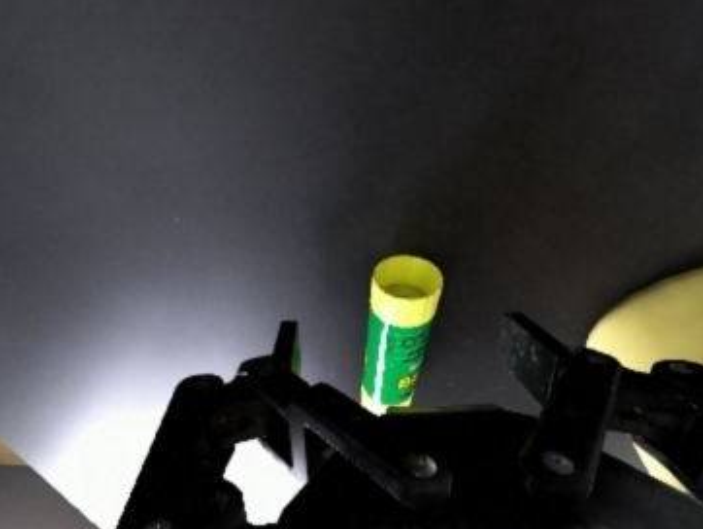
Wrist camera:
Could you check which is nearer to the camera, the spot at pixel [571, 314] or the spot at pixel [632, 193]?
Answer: The spot at pixel [632, 193].
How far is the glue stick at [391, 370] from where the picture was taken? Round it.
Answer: Approx. 0.18m.
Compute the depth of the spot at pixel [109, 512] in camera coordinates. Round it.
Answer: Approx. 0.42m.
